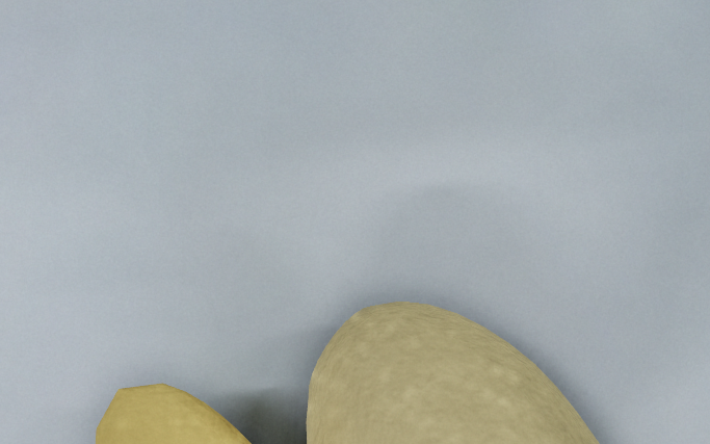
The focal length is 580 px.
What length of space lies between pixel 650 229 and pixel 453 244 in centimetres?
3.5

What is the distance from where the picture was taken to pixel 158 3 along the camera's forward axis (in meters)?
0.11

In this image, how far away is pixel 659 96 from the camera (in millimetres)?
104

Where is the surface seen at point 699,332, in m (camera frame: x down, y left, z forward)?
(0.019, -0.059, 0.097)

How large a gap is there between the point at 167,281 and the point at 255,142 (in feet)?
0.09

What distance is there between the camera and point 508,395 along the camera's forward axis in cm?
6.5

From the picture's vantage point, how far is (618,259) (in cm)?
9.9

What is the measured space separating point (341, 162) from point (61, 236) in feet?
0.16

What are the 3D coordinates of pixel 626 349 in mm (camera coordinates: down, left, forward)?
(22, -46, 97)

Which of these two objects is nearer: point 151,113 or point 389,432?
point 389,432

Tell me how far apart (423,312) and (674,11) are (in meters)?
0.08

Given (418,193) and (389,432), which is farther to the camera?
(418,193)

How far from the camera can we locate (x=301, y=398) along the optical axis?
9.7 centimetres

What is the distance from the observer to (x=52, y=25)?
0.11 m

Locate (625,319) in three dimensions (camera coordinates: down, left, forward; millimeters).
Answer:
(17, -47, 98)

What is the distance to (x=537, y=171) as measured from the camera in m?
0.10

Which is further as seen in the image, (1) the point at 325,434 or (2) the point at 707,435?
(2) the point at 707,435

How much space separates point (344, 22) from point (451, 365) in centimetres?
6.9

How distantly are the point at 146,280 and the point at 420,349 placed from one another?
5.4 centimetres

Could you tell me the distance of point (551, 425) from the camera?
6.4 cm

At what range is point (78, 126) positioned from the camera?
0.11 meters
